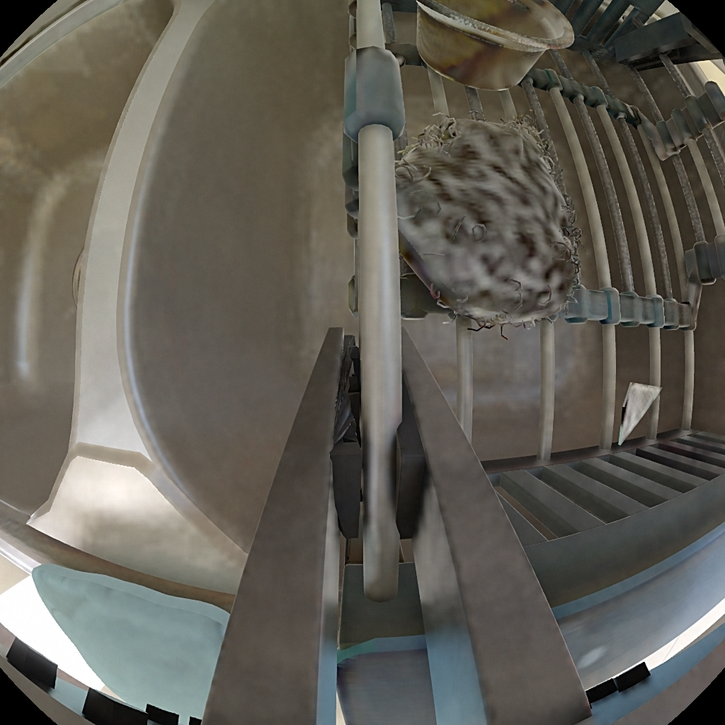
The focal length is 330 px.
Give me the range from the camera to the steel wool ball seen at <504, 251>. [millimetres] 84 mm
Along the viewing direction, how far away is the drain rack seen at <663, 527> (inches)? 1.9 in
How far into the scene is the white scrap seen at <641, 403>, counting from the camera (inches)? 4.4 in
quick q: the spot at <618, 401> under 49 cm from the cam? yes
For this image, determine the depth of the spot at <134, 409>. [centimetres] 8.6 cm
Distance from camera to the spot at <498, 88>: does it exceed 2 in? yes
